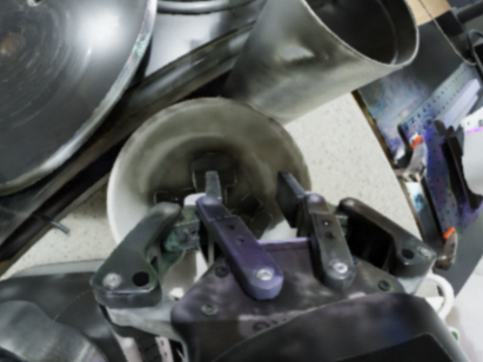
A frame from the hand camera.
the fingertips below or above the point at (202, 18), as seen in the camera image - below
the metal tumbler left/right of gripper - right
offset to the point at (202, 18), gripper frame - left by 2.3 cm; up by 12.4 cm; forward by 12.4 cm
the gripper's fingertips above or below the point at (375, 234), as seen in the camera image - above
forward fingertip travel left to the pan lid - 5.2 cm
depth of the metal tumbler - 15.5 cm
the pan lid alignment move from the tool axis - left by 17.2 cm; up by 12.4 cm
